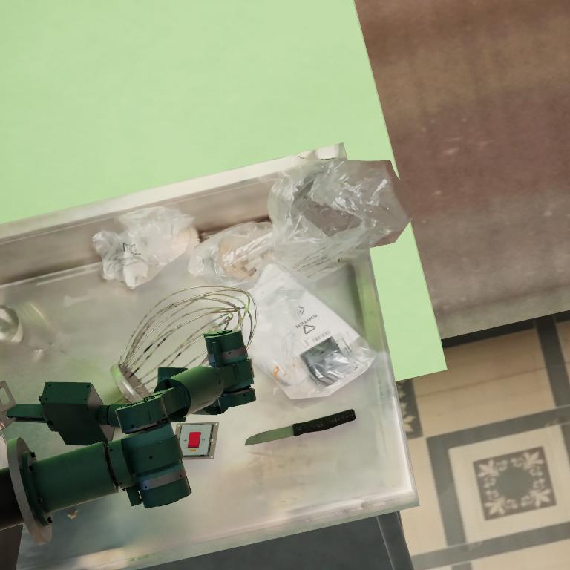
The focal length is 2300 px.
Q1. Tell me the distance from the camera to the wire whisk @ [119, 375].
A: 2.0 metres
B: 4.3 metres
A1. B

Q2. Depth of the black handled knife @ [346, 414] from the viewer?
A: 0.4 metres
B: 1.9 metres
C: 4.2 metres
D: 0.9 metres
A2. C

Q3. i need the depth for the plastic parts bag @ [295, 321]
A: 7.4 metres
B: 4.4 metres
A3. B

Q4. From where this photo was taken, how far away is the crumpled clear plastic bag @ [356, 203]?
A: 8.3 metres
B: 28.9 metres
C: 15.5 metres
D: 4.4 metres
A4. D

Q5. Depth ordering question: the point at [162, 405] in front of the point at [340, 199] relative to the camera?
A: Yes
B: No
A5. A

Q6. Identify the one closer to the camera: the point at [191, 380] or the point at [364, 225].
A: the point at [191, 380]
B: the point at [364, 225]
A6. A

